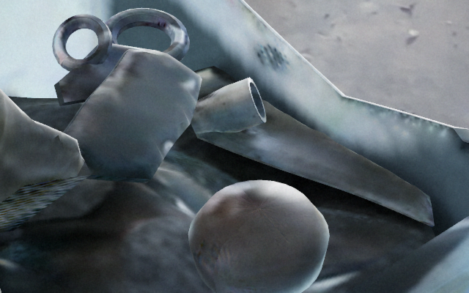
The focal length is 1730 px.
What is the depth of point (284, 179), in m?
0.551
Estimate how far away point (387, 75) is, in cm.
72.4
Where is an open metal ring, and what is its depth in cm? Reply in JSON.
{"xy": [121, 20], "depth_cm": 56.9}
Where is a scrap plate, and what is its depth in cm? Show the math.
Location: (293, 143)
Opposite edges: (200, 98), (404, 180)
Size in pixels = √((404 − 200)² + (180 − 98)²) = 220 px
True size ≈ 6.9 cm
Distance = focal length × true size / size in pixels = 1730 × 6.9 / 220 = 54.3 cm
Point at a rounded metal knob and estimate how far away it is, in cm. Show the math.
Location: (236, 258)
Opposite edges: (188, 236), (329, 236)
Size in pixels = 329 − 188 = 141 px
True size ≈ 3.7 cm
Distance = focal length × true size / size in pixels = 1730 × 3.7 / 141 = 45.4 cm
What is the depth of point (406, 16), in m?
0.755
